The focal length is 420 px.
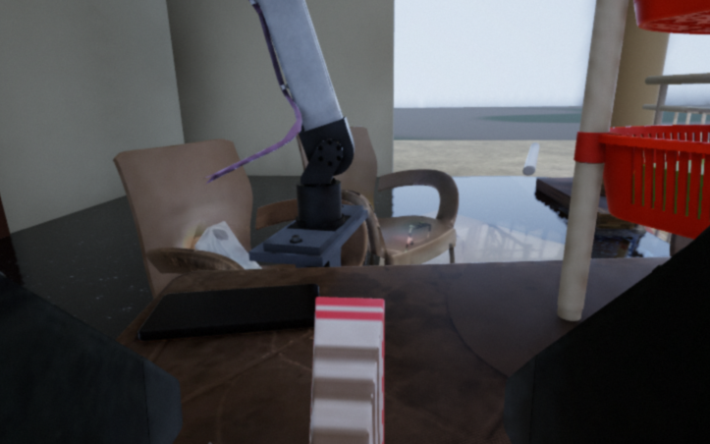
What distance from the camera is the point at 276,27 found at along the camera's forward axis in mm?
516

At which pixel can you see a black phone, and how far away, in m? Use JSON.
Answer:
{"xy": [179, 320], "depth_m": 0.361}

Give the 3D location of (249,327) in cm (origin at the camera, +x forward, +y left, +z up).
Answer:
(35.4, 8.8, -8.8)

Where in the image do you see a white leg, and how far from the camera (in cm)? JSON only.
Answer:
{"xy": [573, 306], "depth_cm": 35.7}

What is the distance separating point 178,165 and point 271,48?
25.45 inches

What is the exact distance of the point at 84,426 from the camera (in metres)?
0.064

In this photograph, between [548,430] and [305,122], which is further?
[305,122]

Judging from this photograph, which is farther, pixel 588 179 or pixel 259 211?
pixel 259 211

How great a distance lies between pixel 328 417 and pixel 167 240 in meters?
1.023

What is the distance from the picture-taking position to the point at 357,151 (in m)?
1.707

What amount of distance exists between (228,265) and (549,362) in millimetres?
733

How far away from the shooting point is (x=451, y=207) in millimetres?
1586

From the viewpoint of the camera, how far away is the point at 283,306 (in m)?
0.381

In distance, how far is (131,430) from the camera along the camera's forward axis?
0.248ft

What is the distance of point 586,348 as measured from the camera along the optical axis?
0.062 metres

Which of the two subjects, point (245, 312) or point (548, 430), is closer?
point (548, 430)

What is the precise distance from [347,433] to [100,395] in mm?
60

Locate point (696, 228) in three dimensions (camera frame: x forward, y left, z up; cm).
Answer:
(27.2, -22.3, -0.4)

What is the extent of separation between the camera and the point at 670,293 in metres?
0.047
